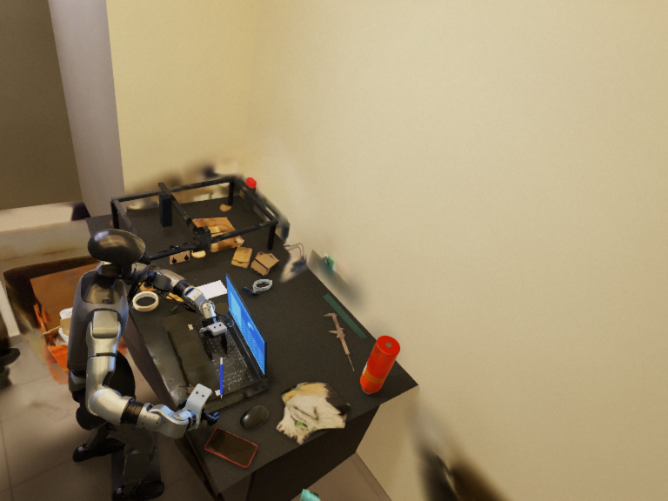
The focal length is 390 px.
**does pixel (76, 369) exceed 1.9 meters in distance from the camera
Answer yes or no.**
No

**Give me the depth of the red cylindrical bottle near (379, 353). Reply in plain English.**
The red cylindrical bottle near (379, 353) sits about 1.32 meters away.

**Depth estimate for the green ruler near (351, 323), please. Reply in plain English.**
I'd say 1.75 meters.

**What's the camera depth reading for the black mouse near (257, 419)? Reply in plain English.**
It's roughly 1.27 meters from the lens.

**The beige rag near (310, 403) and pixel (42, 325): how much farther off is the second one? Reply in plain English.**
The gap is 0.51 meters.

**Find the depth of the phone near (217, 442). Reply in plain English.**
About 1.20 meters from the camera.

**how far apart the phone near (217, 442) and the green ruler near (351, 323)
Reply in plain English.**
Approximately 0.75 meters.

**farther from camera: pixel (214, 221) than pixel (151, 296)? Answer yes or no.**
Yes

